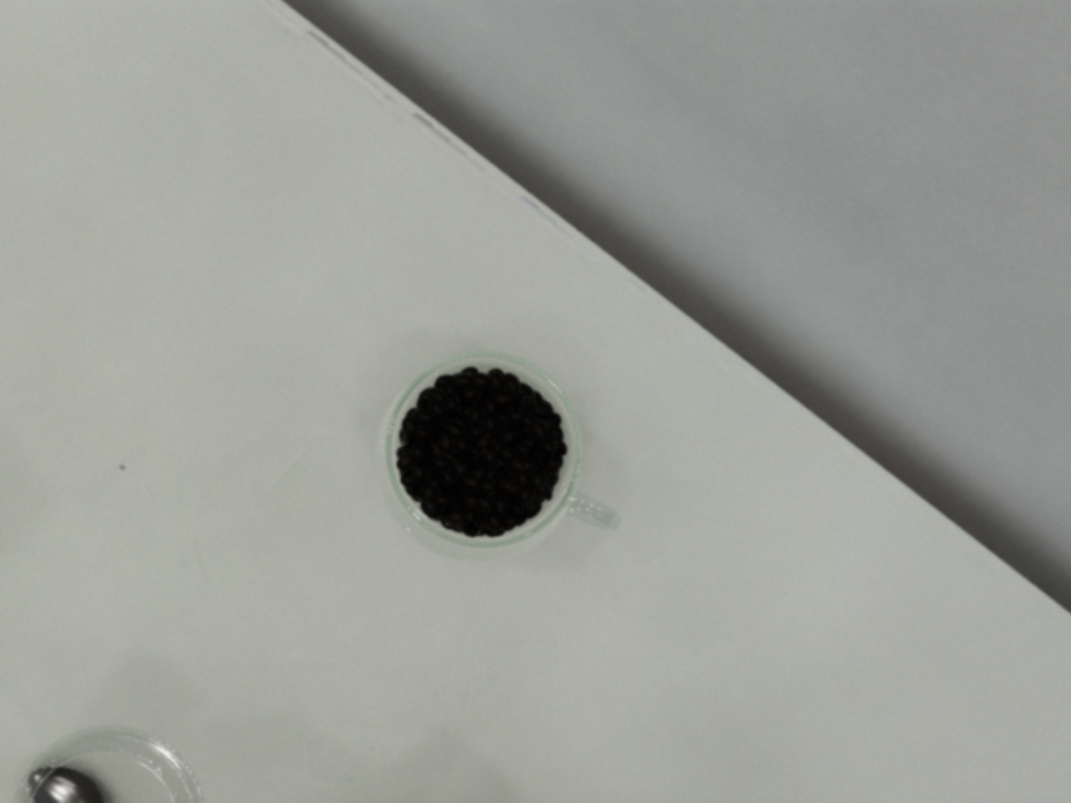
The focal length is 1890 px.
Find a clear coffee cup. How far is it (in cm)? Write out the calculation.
Location: (482, 552)
Endpoints: (386, 507), (579, 423)
Size in the image = sqrt((579 - 386)^2 + (507 - 423)^2) = 210 px
True size: about 10.0 cm
Distance = focal length * true size / size in the image = 1890 * 10.0 / 210 = 90.0 cm
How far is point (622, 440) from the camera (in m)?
0.94
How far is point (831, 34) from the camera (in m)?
0.62
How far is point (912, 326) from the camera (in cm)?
81.3
